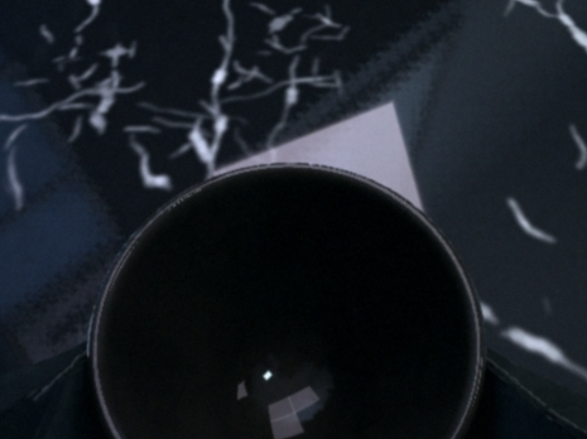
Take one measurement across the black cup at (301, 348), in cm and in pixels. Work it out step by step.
Actual size ≈ 7.7 cm
Endpoints: (87, 348), (486, 348)
Size in pixels = 486 - 87 = 399 px
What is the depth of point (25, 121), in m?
0.256
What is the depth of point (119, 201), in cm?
23.2
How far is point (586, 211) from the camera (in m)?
0.226
